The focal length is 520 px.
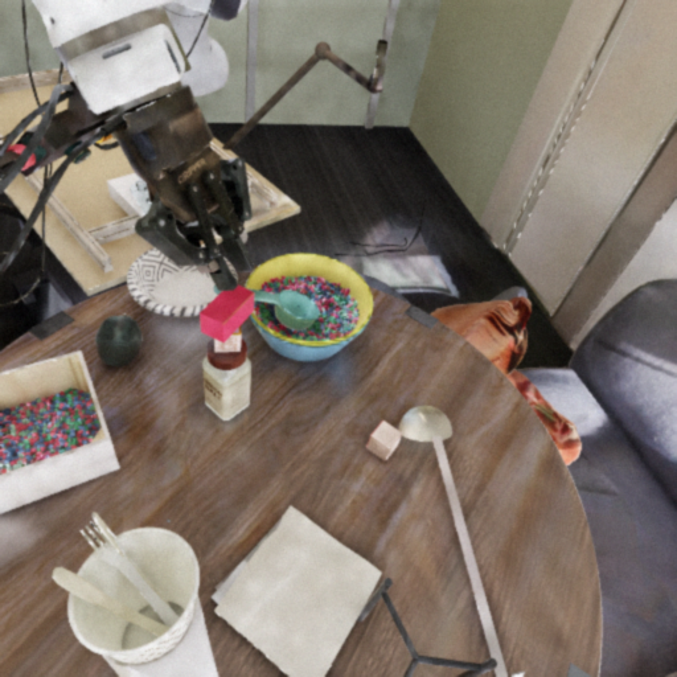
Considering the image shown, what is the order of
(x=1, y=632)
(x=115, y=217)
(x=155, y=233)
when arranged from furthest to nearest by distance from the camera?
(x=115, y=217) > (x=1, y=632) > (x=155, y=233)

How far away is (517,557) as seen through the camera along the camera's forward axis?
1.904 ft

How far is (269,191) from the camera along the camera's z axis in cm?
142.8

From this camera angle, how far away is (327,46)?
1.392 m

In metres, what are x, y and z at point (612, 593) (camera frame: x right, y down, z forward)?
(0.644, 0.597, 1.225)

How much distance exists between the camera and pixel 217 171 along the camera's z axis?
1.575 feet

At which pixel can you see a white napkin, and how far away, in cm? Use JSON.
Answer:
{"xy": [319, 586], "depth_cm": 51.5}

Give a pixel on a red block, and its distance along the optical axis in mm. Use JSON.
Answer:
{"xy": [222, 327], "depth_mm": 529}

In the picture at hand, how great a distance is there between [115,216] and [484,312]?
0.942 meters

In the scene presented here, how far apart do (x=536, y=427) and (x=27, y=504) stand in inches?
24.22

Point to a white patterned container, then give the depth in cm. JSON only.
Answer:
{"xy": [97, 634], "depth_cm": 38.8}

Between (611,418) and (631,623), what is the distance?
61.4 cm

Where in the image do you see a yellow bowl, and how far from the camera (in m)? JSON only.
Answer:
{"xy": [310, 267], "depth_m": 0.772}

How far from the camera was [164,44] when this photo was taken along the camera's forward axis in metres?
0.352

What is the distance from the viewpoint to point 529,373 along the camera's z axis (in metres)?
1.675

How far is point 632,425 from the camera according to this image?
1.532 meters

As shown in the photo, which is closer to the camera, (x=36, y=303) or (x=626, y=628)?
(x=626, y=628)

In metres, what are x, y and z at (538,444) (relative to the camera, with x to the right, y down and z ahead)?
(0.264, 0.140, 0.688)

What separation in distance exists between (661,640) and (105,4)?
150.4cm

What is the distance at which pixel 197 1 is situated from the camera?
0.760 metres

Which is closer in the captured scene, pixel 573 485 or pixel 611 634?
pixel 573 485

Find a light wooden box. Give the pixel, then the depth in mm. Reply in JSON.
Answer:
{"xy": [57, 475], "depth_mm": 533}
